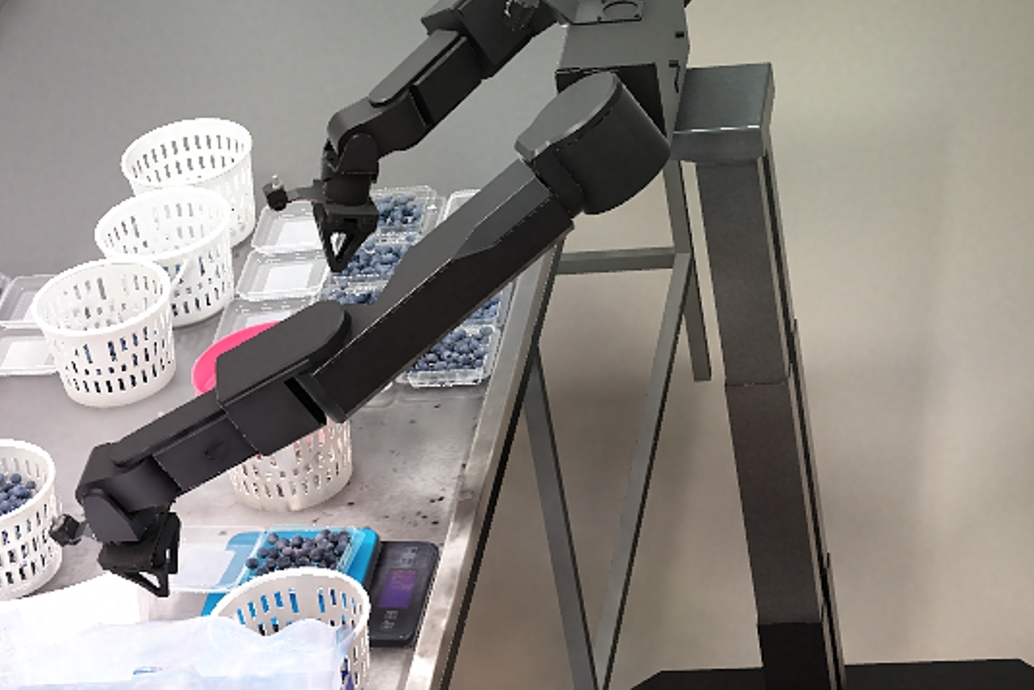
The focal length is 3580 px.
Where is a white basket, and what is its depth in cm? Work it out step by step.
Pixel: (57, 341)
Edges: (46, 340), (171, 325)
Apparent span = √((171 - 46)² + (340 - 325)²) = 126 px
Actual span ≈ 15.9 cm
Depth = focal length · actual span / apparent span = 3580 · 15.9 / 126 = 451.8 cm
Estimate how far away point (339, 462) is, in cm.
426.9
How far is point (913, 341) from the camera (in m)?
5.95
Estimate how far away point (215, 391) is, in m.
3.90
